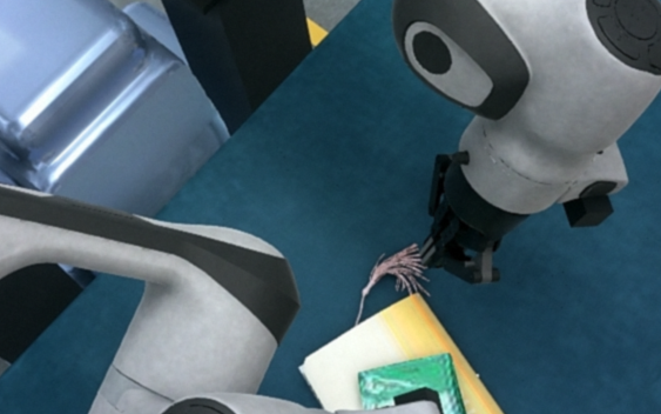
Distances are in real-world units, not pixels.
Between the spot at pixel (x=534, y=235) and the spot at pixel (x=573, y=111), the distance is 408 mm.
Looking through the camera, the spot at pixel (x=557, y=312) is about 907 mm away.
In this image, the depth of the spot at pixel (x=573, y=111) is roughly 553 mm.
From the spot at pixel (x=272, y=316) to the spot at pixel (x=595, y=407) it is 440 mm.
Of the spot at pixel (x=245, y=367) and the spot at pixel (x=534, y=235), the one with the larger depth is the spot at pixel (x=534, y=235).
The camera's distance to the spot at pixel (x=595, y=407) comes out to 863 mm.
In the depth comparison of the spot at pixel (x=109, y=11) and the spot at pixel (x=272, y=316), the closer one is the spot at pixel (x=272, y=316).
